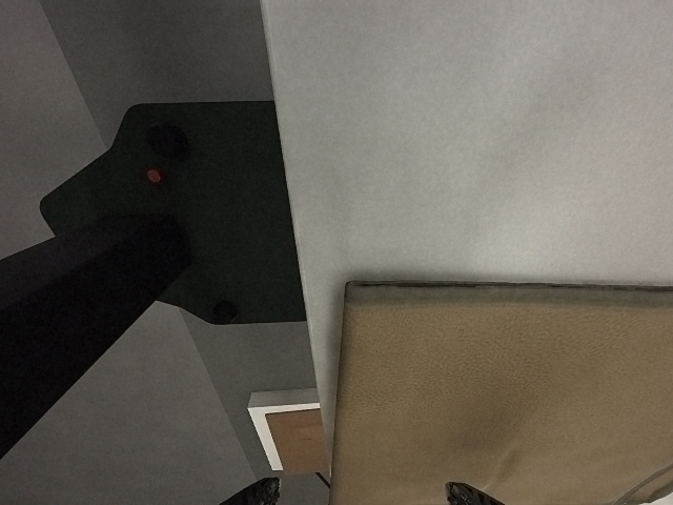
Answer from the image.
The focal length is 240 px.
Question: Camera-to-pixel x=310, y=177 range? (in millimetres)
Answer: about 108 mm

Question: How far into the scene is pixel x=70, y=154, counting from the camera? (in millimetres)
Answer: about 808 mm

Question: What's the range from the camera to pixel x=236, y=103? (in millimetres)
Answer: about 480 mm

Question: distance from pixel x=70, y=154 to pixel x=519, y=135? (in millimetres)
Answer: about 1239 mm

